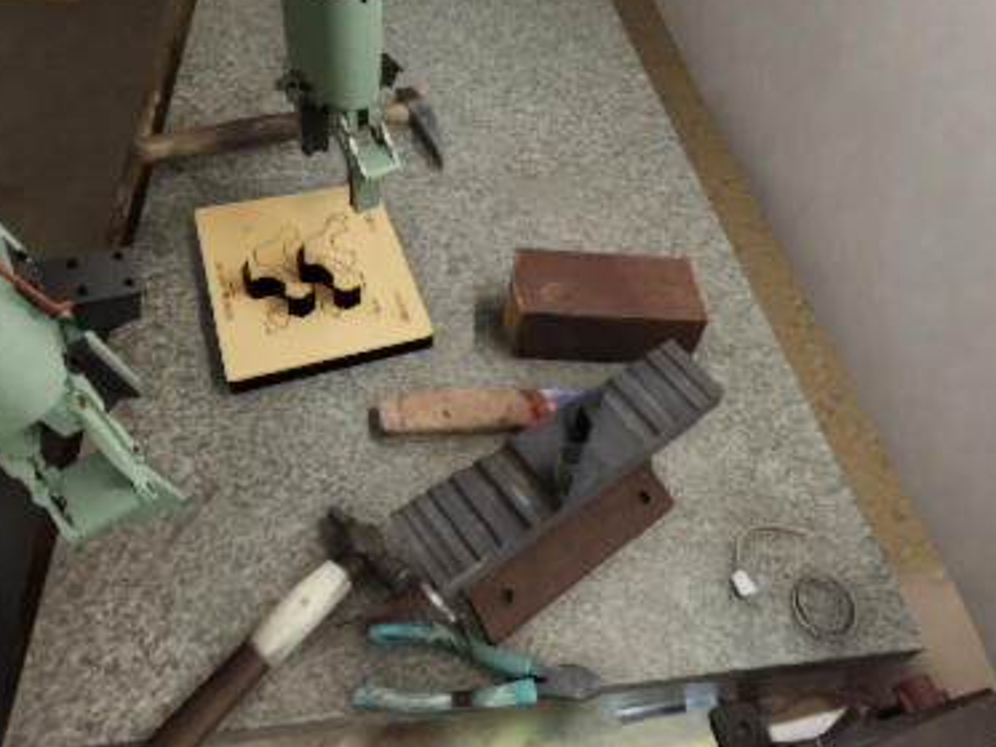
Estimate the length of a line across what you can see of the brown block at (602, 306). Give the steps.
Actual size: about 16.9 cm
Endpoints: (507, 302), (707, 312)
Size in pixels = sqrt((707 - 507)^2 + (312 - 302)^2) = 200 px
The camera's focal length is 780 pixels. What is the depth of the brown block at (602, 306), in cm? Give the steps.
Depth = focal length * actual size / size in pixels = 780 * 16.9 / 200 = 65.9 cm
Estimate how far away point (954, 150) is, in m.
0.623
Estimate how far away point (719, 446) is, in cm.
65.7
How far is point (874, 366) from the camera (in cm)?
72.9
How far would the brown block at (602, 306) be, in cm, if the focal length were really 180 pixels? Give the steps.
Depth = focal length * actual size / size in pixels = 180 * 16.9 / 200 = 15.2 cm
